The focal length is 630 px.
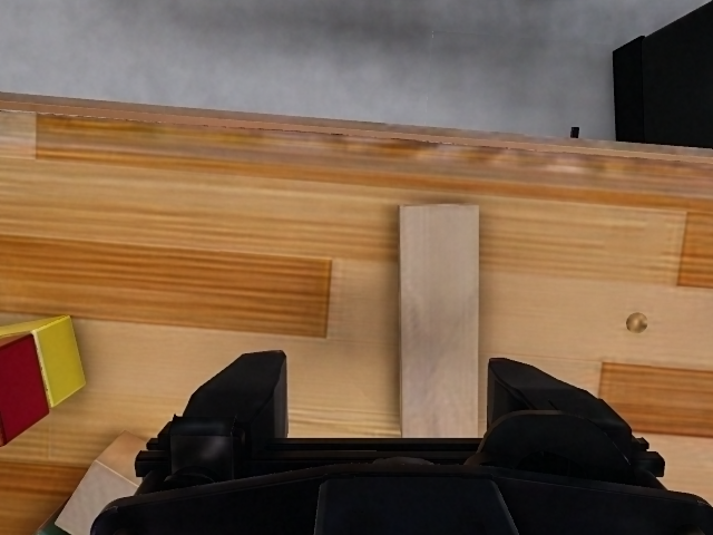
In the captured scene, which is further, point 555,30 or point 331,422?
point 555,30

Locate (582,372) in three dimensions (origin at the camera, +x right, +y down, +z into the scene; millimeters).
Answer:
(89, 42, 250)

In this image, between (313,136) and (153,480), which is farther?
(313,136)

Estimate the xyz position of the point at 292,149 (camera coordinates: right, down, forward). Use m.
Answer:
(-0.024, -0.045, 0.241)

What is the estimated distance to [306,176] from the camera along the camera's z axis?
0.794 ft

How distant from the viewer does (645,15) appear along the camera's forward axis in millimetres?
751

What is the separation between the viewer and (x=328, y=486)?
0.10 meters

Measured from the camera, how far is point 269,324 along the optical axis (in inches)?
9.81

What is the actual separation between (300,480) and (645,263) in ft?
0.63

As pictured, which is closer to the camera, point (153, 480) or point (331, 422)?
point (153, 480)

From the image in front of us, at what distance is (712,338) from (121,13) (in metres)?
0.74

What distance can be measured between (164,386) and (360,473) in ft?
0.56

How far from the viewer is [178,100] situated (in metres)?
0.77

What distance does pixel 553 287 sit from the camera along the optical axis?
246 mm

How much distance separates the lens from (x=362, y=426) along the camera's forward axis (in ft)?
0.83

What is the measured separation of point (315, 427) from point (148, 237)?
0.10 m

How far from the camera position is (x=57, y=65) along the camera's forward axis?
76.3cm
